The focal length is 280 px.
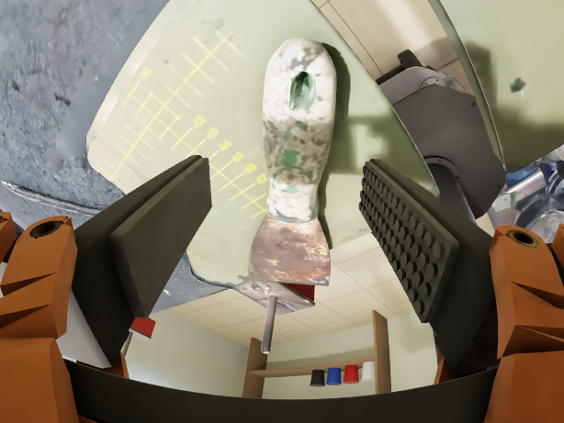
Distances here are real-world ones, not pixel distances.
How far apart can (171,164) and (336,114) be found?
103mm

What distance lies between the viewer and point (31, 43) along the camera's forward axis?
0.334ft

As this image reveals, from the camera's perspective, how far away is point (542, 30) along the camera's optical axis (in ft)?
0.24

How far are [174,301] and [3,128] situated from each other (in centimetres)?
26.8

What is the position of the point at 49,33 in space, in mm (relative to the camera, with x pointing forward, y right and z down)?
(99, -136, -102)

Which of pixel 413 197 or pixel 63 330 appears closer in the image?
pixel 63 330

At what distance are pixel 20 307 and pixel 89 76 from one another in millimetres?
159

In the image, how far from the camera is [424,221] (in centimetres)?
5.4

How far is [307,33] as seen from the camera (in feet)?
0.34

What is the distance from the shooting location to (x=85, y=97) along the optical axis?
13.1 cm

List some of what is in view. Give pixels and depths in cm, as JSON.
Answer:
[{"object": "rusty scraper", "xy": [294, 94], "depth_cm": 10.6}]

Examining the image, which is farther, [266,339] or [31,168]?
[266,339]

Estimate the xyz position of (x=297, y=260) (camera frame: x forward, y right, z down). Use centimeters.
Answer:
(21.1, 1.1, 3.7)

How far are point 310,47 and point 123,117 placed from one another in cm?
11.6

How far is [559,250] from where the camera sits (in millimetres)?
33

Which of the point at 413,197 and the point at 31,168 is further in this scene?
the point at 31,168

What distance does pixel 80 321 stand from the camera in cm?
3.5

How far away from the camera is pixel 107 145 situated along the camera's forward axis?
157 millimetres
